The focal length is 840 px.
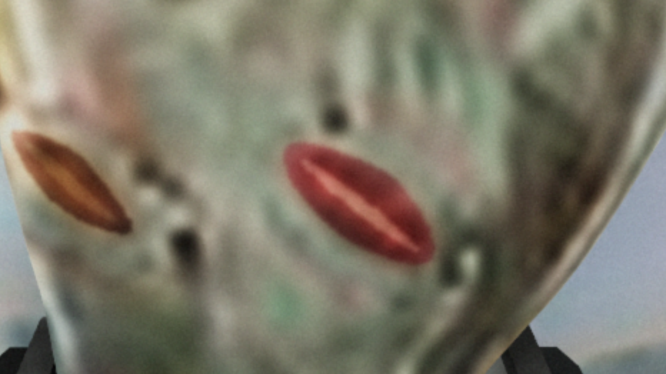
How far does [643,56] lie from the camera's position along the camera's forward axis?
10.4 centimetres

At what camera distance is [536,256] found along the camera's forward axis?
0.351 feet

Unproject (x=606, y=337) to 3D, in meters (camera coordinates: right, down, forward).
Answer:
(0.049, 0.027, 0.152)

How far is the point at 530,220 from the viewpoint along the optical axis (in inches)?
4.11

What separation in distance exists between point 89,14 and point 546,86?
0.055 metres

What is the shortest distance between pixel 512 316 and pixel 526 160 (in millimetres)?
22

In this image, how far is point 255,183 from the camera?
4.00 inches

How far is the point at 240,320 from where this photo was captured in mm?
106

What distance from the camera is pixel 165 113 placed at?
9.9 centimetres

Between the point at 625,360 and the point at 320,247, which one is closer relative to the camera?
the point at 320,247

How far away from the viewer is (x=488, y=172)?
0.332 feet

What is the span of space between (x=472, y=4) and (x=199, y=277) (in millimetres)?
47

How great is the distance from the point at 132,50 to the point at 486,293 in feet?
0.175

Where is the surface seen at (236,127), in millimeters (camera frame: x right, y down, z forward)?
(-11, -7, 99)

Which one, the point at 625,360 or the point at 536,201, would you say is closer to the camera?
the point at 536,201

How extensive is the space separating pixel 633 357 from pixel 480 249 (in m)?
0.066

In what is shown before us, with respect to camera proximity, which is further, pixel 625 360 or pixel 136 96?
pixel 625 360

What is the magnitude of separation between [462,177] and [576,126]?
0.61 inches

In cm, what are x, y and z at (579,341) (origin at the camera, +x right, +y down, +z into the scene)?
(4.4, 2.8, 15.2)

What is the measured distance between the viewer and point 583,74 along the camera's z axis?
0.337ft

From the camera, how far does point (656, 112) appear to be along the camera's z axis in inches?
4.24
